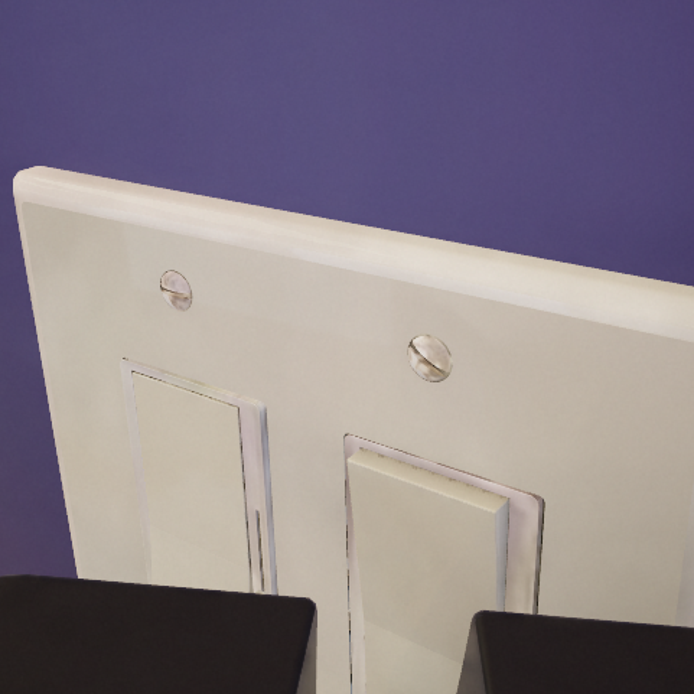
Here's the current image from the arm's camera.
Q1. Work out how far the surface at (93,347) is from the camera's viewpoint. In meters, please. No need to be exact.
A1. Approximately 0.17 m.

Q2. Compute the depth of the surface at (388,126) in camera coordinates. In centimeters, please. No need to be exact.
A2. The camera is 13 cm from the surface at (388,126).

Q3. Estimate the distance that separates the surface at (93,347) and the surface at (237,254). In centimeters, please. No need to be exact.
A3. 4 cm

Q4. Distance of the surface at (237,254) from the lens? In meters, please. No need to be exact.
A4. Around 0.14 m.

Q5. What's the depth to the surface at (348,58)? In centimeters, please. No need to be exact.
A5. I'd estimate 13 cm.

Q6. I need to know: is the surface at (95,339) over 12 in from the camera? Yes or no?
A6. no

